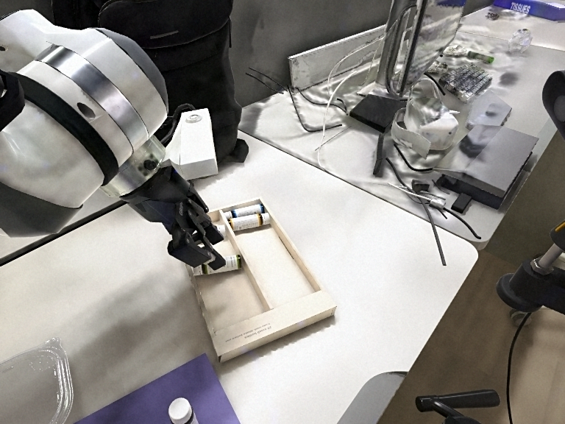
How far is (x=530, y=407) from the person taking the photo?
111.1 centimetres

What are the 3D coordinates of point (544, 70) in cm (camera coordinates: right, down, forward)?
(107.4, -58.2, 142.2)

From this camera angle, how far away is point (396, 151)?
900 mm

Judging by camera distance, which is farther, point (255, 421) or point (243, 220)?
point (243, 220)

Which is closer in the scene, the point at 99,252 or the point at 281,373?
the point at 281,373

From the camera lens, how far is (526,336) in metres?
1.300

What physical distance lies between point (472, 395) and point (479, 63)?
57.06 inches

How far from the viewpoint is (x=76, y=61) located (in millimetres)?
249

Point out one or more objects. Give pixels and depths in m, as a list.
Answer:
- light grey slab (488,103): 1.118 m
- bottle (248,220): 0.647 m

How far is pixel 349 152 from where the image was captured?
88.8cm

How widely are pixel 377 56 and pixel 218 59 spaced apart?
997 mm

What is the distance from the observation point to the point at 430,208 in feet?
2.380

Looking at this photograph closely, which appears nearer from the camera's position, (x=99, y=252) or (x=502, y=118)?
(x=99, y=252)

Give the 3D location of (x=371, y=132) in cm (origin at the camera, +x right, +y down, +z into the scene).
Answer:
(24.9, -22.2, 97.3)

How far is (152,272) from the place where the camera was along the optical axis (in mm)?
579

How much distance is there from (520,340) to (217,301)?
50.58 inches

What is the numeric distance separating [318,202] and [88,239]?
17.68 inches

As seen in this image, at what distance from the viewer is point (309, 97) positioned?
115.0 cm
